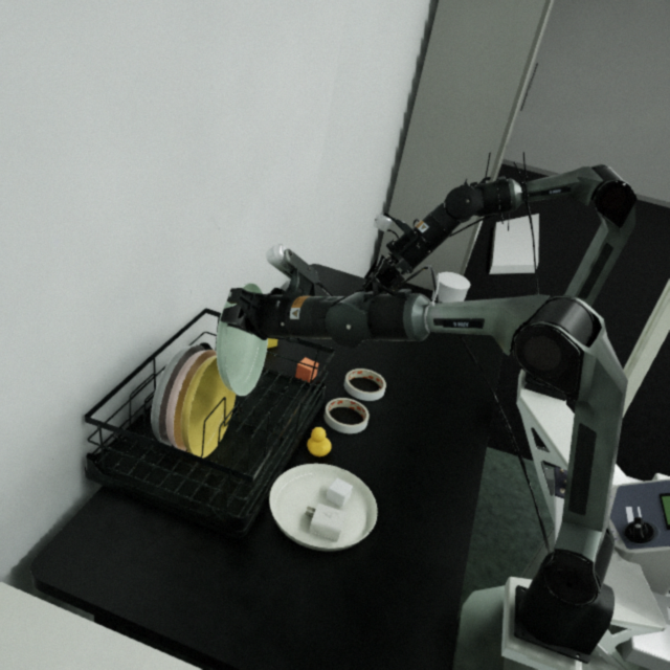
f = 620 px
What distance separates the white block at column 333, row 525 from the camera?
0.998 m

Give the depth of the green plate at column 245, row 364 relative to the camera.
1.056 m

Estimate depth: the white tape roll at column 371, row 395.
1.335 m

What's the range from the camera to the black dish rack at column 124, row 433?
0.966 m

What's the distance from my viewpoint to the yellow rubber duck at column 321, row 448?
1.160 m

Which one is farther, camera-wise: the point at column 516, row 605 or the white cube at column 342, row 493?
The white cube at column 342, row 493

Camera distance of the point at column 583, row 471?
0.677 m

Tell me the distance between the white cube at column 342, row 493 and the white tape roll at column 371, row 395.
0.316 m

